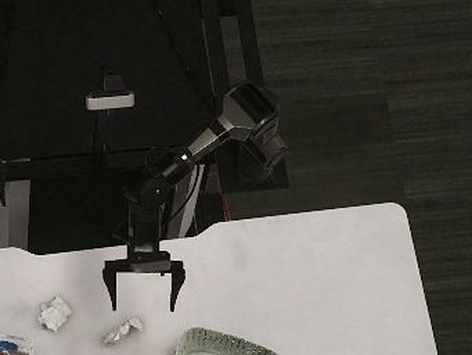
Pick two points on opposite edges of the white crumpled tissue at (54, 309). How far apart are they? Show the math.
Actual span ~ 5.8 cm
Opposite edges: (44, 323), (62, 300)
Apparent span = sqrt((62 - 44)**2 + (323 - 300)**2) = 29 px
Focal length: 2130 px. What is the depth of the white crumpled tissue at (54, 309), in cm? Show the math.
Distance from the camera = focal length * actual span / apparent span = 2130 * 5.8 / 29 = 426.0 cm
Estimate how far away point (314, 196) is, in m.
5.190
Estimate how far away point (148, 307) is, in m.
4.251
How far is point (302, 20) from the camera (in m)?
5.392
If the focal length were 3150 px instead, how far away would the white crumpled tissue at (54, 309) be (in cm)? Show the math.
Distance from the camera = focal length * actual span / apparent span = 3150 * 5.8 / 29 = 630.0 cm
